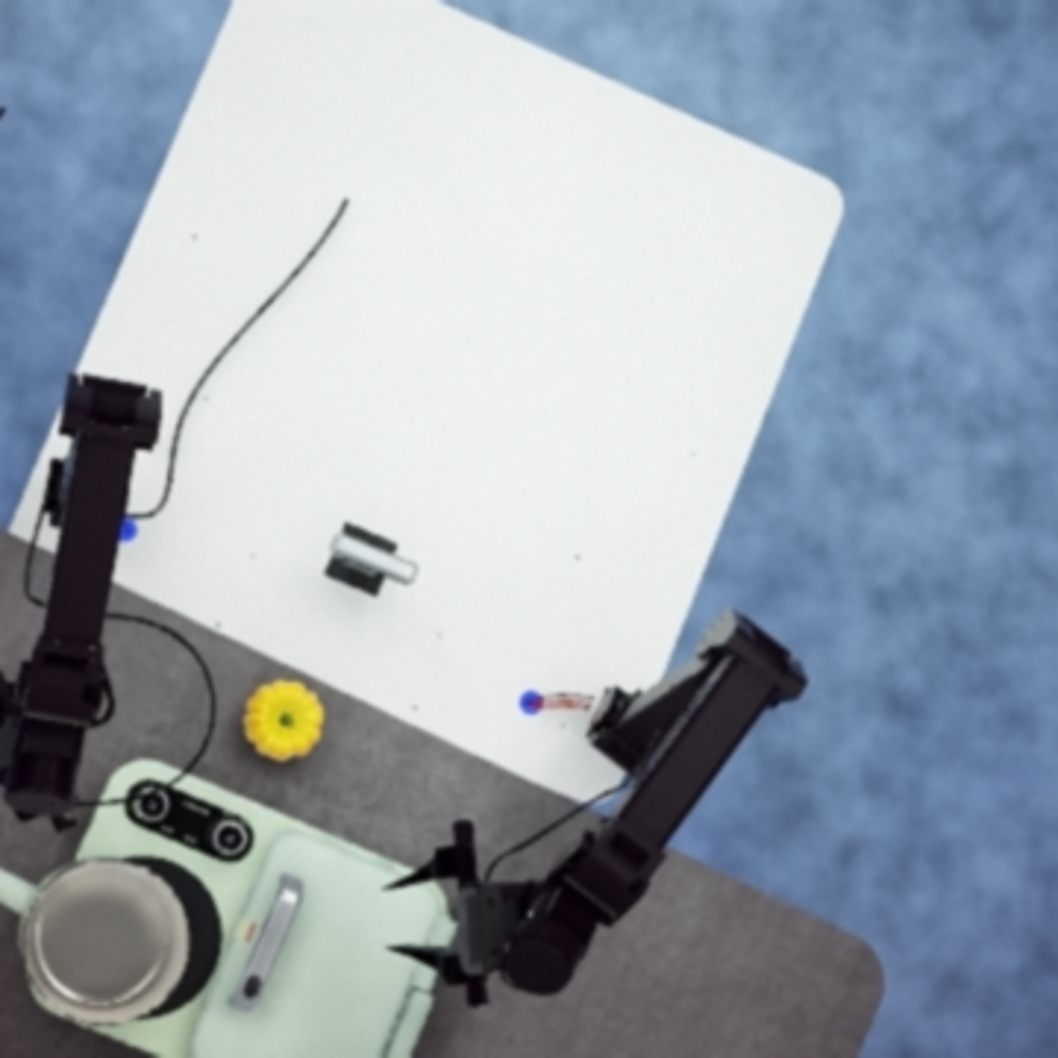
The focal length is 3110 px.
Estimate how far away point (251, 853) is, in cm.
310.8
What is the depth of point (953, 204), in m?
4.169
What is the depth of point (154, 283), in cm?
318.5
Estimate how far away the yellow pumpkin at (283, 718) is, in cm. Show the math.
Actual span ≈ 8.0 cm
Opposite edges: (283, 681), (283, 761)
Apparent span = 761 - 681 = 80 px
Depth = focal length * actual span / apparent span = 3110 * 8.0 / 80 = 311.0 cm
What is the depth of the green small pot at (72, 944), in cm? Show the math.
Actual span ≈ 14.7 cm
Opposite edges: (66, 1016), (70, 864)
Apparent span = sqrt((70 - 66)^2 + (1016 - 864)^2) = 152 px
Depth = focal length * actual span / apparent span = 3110 * 14.7 / 152 = 300.8 cm
